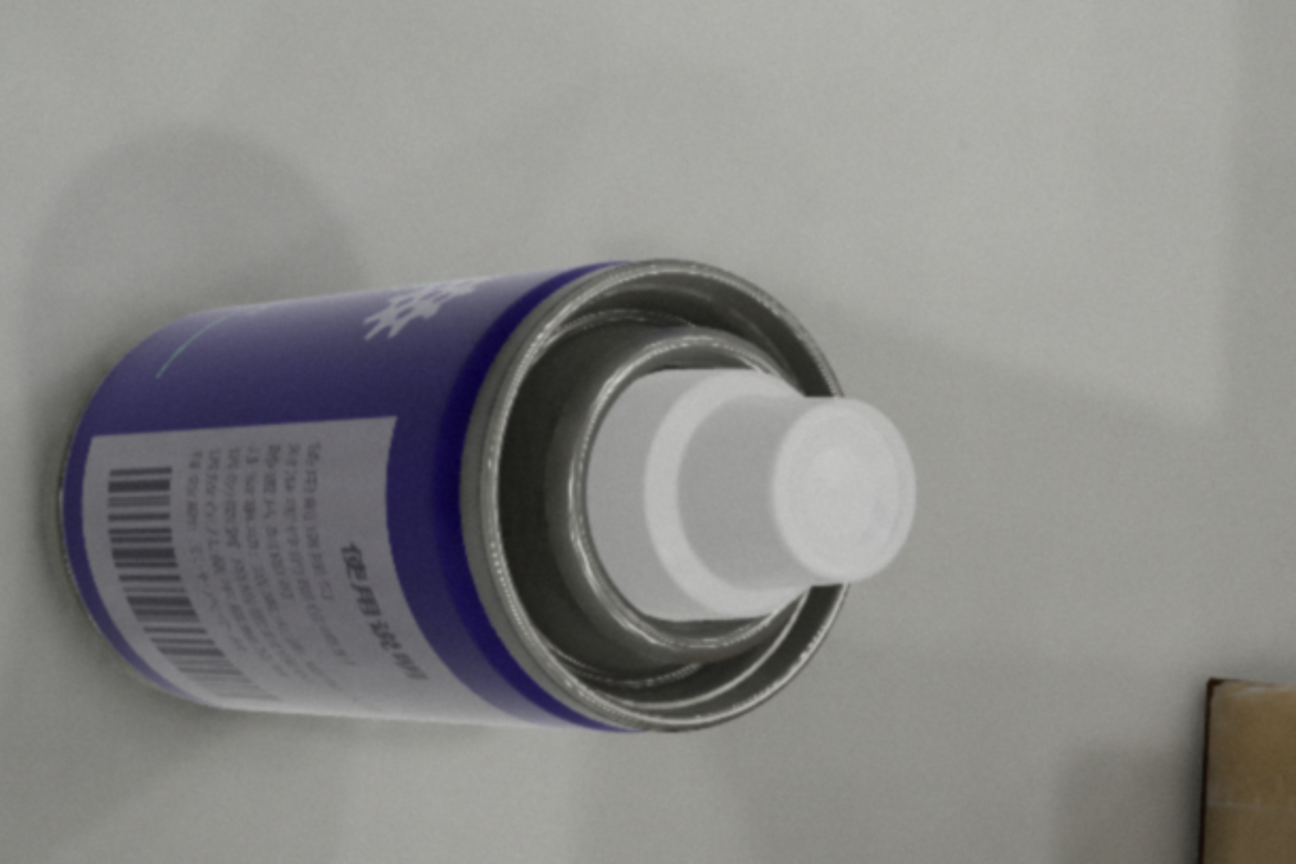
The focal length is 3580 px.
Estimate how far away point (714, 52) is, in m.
0.463
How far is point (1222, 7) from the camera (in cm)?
51.9
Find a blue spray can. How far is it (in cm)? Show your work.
Pixel: (417, 544)
Endpoints: (438, 282), (452, 723)
Size in the image = √((452 − 438)² + (723 − 282)²) = 441 px
Real size ≈ 4.4 cm
Distance from the camera = focal length × real size ÷ size in the image = 3580 × 4.4 ÷ 441 = 35.7 cm
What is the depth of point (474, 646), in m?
0.339
